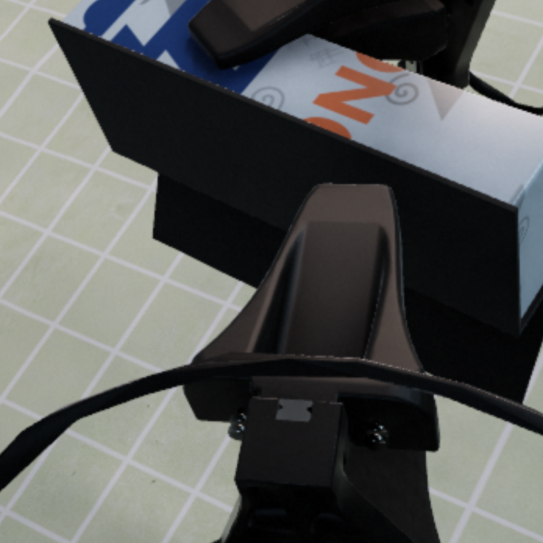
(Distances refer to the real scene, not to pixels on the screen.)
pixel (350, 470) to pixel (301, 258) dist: 101 millimeters
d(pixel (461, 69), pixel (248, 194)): 95 millimeters
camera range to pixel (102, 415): 557 millimeters
